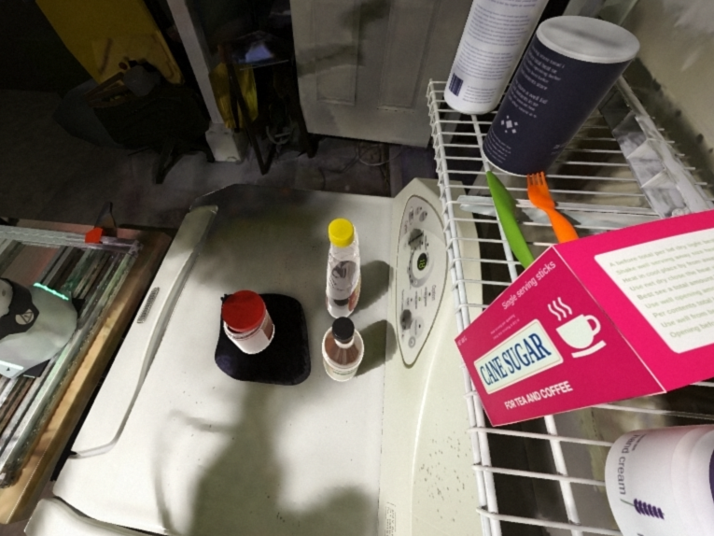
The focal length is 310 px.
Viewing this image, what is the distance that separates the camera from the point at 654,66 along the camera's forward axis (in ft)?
1.64

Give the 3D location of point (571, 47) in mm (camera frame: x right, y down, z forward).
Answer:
(179, -194, 277)

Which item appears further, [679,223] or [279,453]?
[279,453]

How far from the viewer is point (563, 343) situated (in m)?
0.17

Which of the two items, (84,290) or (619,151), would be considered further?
(84,290)

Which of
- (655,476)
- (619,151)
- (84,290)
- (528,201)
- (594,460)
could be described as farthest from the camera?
(84,290)

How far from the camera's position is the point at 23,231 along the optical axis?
705mm

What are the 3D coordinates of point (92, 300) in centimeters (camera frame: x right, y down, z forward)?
(-61.3, 6.9, 64.1)

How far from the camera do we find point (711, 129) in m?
0.43

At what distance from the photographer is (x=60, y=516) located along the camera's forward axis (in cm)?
45.4

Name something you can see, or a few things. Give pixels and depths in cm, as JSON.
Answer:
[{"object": "dark blue canister", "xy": [556, 77], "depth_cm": 29.2}, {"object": "pink sugar box", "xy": [671, 295], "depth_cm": 14.9}, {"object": "white bottle", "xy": [479, 71], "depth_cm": 39.4}, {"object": "clear bottle", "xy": [340, 298], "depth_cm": 52.7}]

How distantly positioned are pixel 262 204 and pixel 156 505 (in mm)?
584

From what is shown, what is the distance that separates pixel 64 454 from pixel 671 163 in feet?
6.02

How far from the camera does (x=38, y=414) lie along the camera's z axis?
0.54 m

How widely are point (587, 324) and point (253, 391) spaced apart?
51.9 centimetres

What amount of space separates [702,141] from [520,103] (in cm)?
29.0

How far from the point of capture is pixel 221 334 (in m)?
0.57

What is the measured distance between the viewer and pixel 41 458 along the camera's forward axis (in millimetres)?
527
